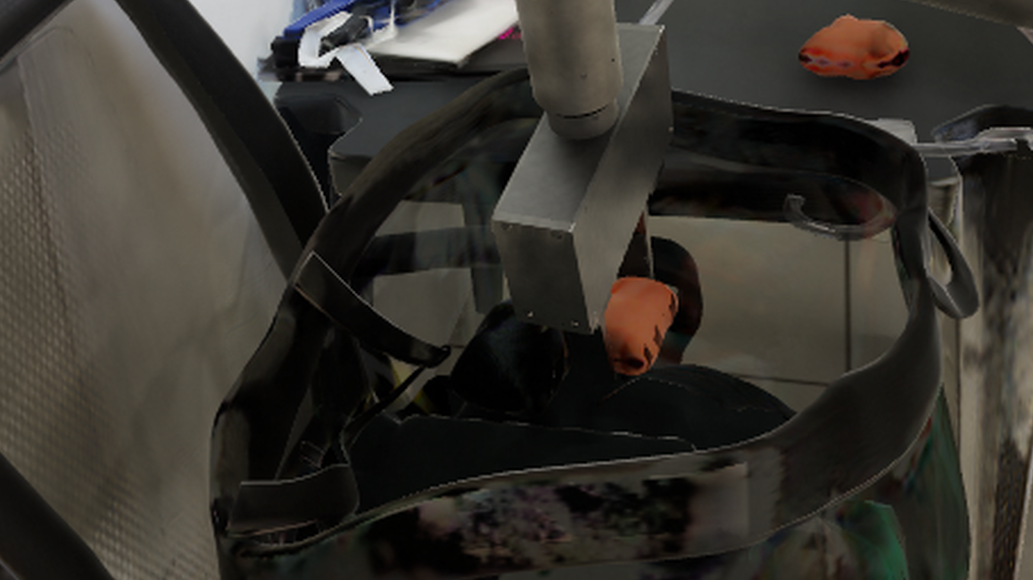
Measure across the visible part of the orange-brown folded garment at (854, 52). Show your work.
Real size ≈ 4.8 cm
Edge pixels: (852, 77), (857, 20)
Apparent size = √((857 − 852)² + (77 − 20)²) = 57 px
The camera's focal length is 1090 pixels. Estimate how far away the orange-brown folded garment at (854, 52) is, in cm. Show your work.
Distance from the camera = focal length × real size ÷ apparent size = 1090 × 4.8 ÷ 57 = 91.8 cm
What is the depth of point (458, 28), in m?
1.07
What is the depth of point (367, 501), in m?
0.68
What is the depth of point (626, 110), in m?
0.58
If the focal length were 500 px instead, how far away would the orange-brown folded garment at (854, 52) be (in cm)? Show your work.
Distance from the camera = focal length × real size ÷ apparent size = 500 × 4.8 ÷ 57 = 42.1 cm
